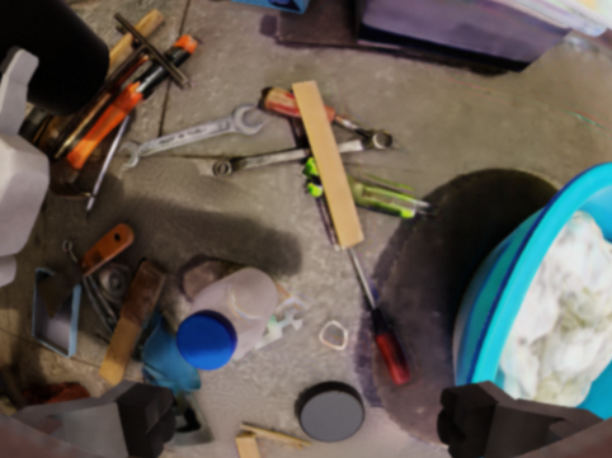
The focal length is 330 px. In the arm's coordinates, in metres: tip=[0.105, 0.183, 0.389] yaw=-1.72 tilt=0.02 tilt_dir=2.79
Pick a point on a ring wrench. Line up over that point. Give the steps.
Ring wrench: at (287, 157)
Going straight down, the gripper lands at: (310, 278)
Gap right in the picture: about -0.025 m
Gap up in the picture: about 0.139 m
Picture right, in the arm's axes = (cos(yaw), sin(yaw)) = (cos(-1.72), sin(-1.72)) = (-0.149, -0.989)
Picture up, in the arm's axes = (-sin(yaw), cos(yaw)) = (0.989, -0.149)
Move = gap right * picture right + gap up * picture up = -0.025 * (-0.149, -0.989) + 0.139 * (0.989, -0.149) = (0.141, 0.004) m
Goal = tip + move = (0.105, 0.183) + (0.141, 0.004) = (0.246, 0.187) m
Distance to move = sqrt(0.141^2 + 0.004^2) = 0.141 m
Already lined up (within 0.02 m)? 0.141 >= 0.02, so no
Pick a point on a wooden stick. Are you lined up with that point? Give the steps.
Wooden stick: at (348, 226)
Going straight down, the gripper lands at: (310, 278)
Gap right in the picture: about 0.044 m
Gap up in the picture: about 0.059 m
Picture right, in the arm's axes = (cos(yaw), sin(yaw)) = (cos(-1.72), sin(-1.72)) = (-0.149, -0.989)
Picture up, in the arm's axes = (-sin(yaw), cos(yaw)) = (0.989, -0.149)
Move = gap right * picture right + gap up * picture up = 0.044 * (-0.149, -0.989) + 0.059 * (0.989, -0.149) = (0.052, -0.052) m
Goal = tip + move = (0.105, 0.183) + (0.052, -0.052) = (0.157, 0.131) m
Distance to move = sqrt(0.052^2 + (-0.052)^2) = 0.074 m
Lined up (within 0.02 m)? 0.074 >= 0.02, so no
